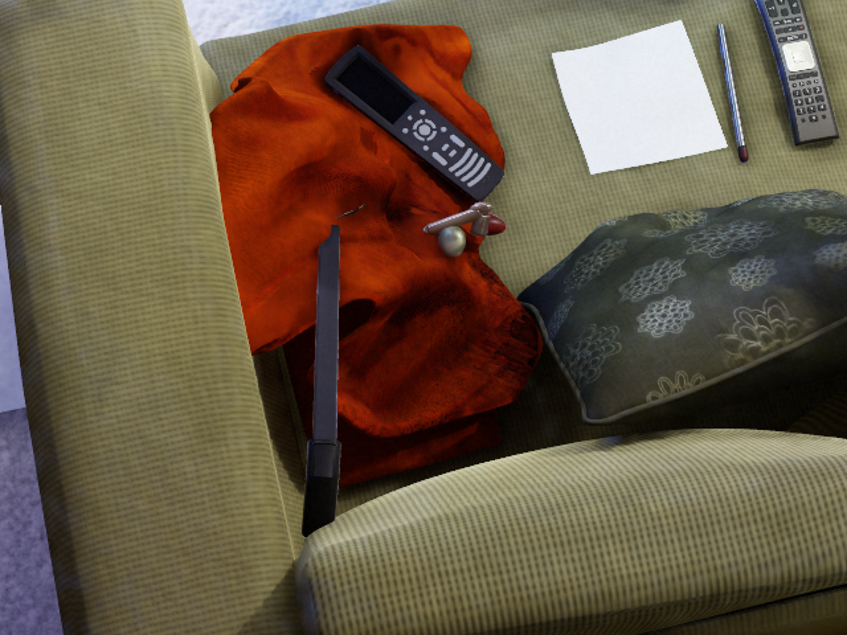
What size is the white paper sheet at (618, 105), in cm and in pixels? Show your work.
Actual size ≈ 16.6 cm
Edges: (570, 118), (705, 83)
Apparent size = √((705 - 570)² + (118 - 83)²) = 139 px
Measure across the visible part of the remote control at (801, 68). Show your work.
Actual size ≈ 5.1 cm
Edges: (779, 74), (820, 63)
Apparent size = √((820 - 779)² + (74 - 63)²) = 42 px
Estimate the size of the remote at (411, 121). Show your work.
Actual size ≈ 23.1 cm
Edges: (338, 60), (493, 190)
Apparent size = √((493 - 338)² + (190 - 60)²) = 202 px
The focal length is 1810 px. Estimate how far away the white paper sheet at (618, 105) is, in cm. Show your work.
Distance = focal length × actual size / apparent size = 1810 × 16.6 / 139 = 216.2 cm
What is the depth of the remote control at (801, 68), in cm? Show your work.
Distance = focal length × actual size / apparent size = 1810 × 5.1 / 42 = 219.8 cm
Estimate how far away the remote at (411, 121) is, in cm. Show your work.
Distance = focal length × actual size / apparent size = 1810 × 23.1 / 202 = 207.0 cm
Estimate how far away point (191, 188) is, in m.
1.707
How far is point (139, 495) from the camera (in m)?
1.586
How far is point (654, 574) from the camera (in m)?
1.470
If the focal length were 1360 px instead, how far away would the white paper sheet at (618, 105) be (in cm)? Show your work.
Distance = focal length × actual size / apparent size = 1360 × 16.6 / 139 = 162.4 cm
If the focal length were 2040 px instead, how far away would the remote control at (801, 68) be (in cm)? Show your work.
Distance = focal length × actual size / apparent size = 2040 × 5.1 / 42 = 247.7 cm
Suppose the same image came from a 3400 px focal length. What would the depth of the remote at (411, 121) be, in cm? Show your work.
Distance = focal length × actual size / apparent size = 3400 × 23.1 / 202 = 388.8 cm
